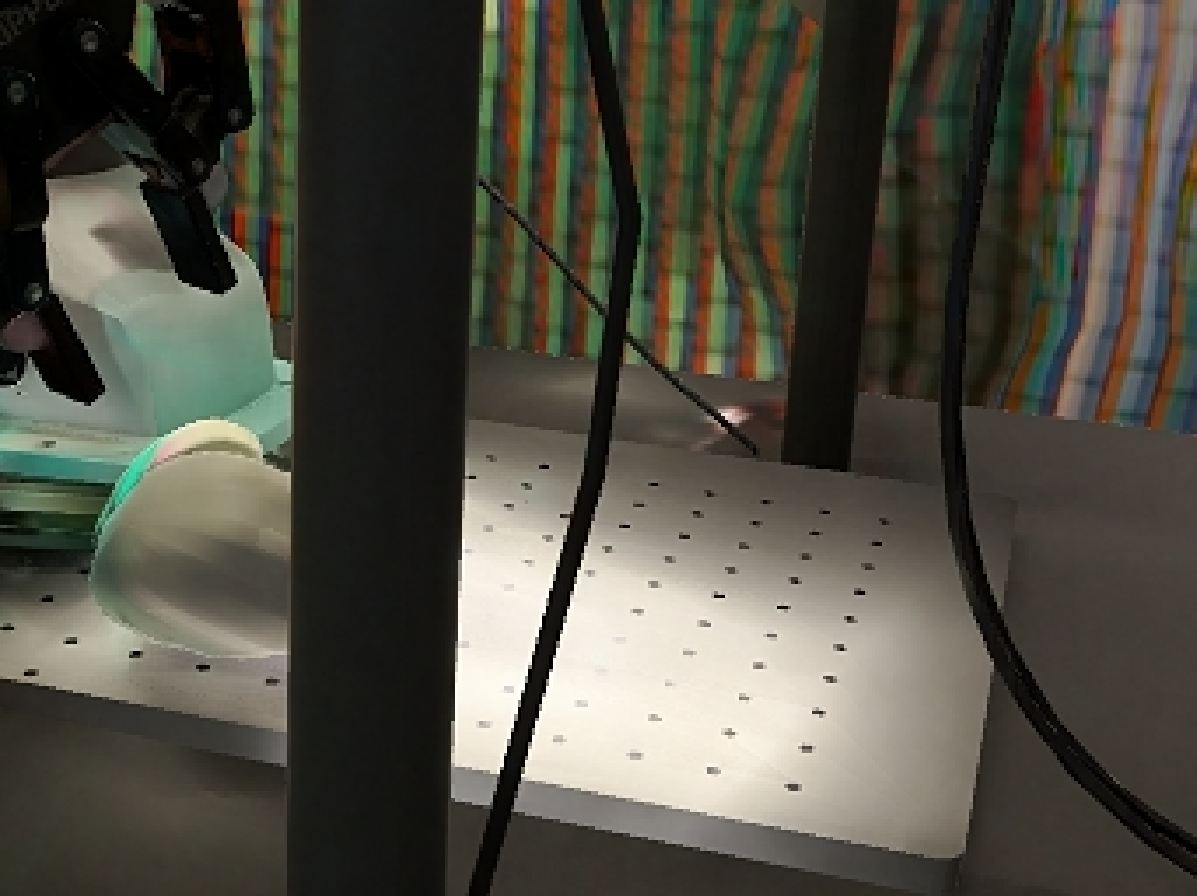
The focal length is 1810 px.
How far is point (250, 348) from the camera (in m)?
0.739
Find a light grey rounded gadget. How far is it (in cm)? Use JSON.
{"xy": [194, 491], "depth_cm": 56.3}
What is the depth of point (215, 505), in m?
0.556
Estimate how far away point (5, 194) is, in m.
0.480
